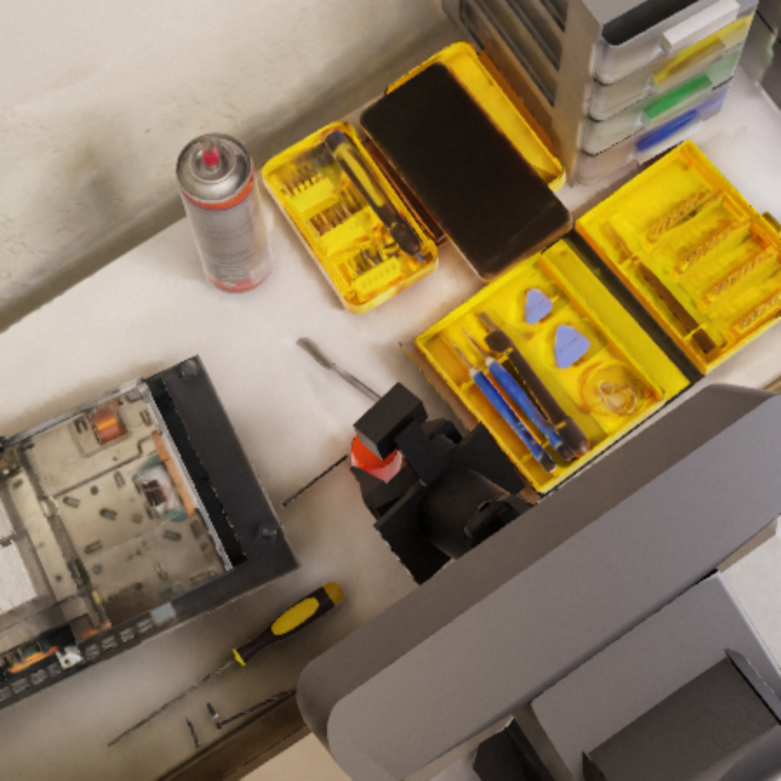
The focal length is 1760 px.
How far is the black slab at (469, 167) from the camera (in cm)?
134.0
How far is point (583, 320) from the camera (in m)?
1.301
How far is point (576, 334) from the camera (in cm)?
128.4
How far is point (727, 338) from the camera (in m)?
1.281
